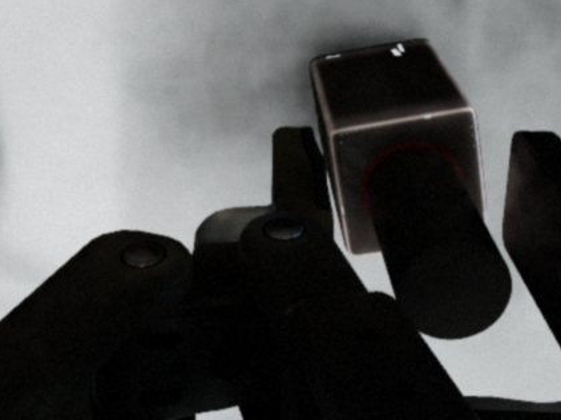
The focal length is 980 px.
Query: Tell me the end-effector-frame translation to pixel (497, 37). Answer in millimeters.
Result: Move 27 mm to the right, 11 mm up and 48 mm forward.
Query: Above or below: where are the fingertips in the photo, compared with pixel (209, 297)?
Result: The fingertips appear above pixel (209, 297) in the photo.
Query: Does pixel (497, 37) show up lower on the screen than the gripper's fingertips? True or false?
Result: False.
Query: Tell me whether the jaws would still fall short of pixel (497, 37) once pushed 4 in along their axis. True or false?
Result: false
